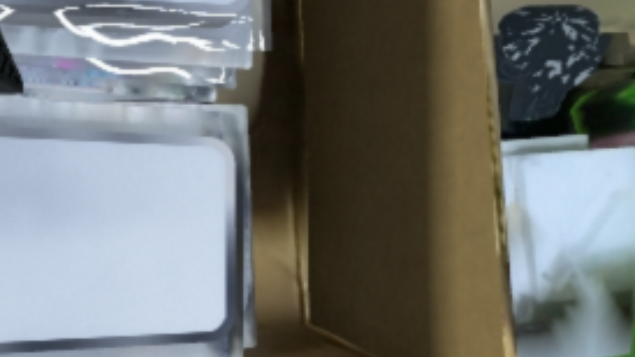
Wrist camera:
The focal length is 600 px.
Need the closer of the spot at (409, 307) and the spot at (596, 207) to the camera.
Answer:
spot at (409, 307)
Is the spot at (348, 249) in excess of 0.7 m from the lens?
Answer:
No.
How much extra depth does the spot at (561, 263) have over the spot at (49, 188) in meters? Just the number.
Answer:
0.817
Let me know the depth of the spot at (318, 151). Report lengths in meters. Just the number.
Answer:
0.431
